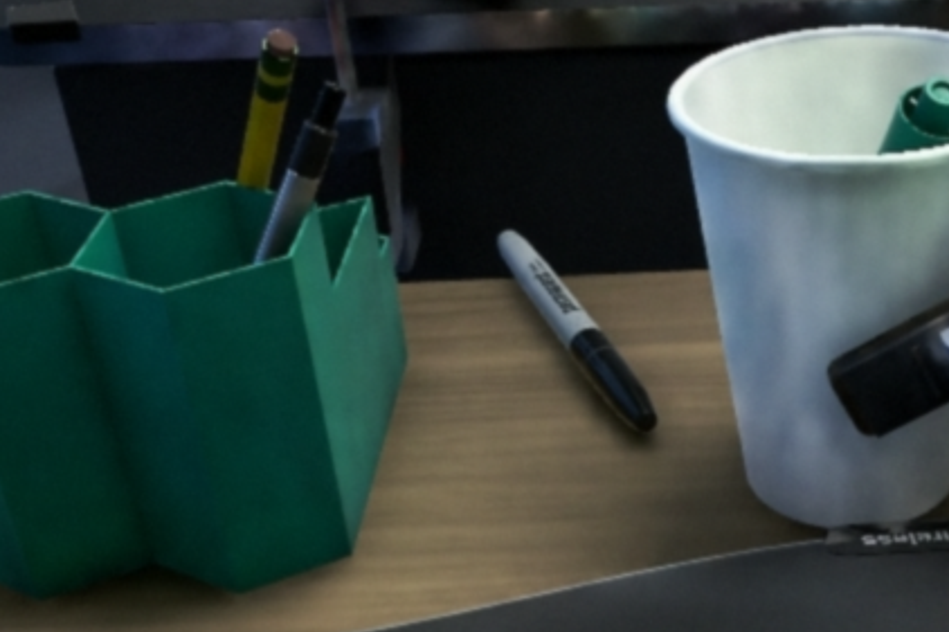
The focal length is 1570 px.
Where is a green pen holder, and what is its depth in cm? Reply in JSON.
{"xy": [257, 466], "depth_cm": 38.4}
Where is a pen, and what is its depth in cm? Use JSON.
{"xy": [306, 172], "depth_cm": 37.7}
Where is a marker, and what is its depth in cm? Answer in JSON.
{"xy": [552, 295], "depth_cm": 50.2}
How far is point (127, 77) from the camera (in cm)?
70.4
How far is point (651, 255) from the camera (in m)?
0.74
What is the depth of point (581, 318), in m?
0.49
